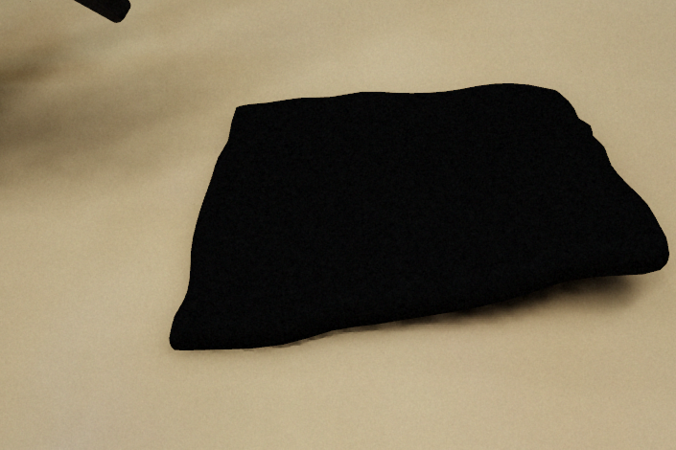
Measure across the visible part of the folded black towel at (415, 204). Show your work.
Physical size ≈ 16.3 cm
Opposite edges: (193, 233), (622, 178)
Apparent size = √((622 - 193)² + (233 - 178)²) = 433 px
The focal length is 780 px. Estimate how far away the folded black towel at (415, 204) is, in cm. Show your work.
Distance from the camera = focal length · physical size / apparent size = 780 · 16.3 / 433 = 29.4 cm
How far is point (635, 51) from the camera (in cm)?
42.7
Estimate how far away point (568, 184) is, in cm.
28.8
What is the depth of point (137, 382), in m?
0.258
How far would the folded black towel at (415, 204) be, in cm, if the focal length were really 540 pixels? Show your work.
Distance from the camera = focal length · physical size / apparent size = 540 · 16.3 / 433 = 20.3 cm
